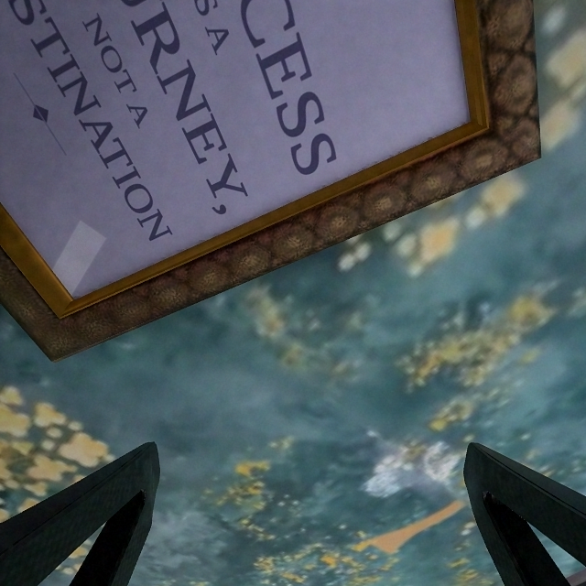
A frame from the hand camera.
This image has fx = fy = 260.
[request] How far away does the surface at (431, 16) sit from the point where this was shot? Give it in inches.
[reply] I'd say 3.6 in.
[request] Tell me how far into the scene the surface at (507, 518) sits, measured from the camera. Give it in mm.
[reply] It's 69 mm away.
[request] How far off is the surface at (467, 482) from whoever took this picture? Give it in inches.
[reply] Somewhere near 3.2 in.
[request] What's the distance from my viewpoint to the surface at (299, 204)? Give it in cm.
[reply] Roughly 10.9 cm.
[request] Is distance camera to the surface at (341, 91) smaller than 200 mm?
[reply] Yes
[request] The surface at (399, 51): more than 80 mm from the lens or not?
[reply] Yes
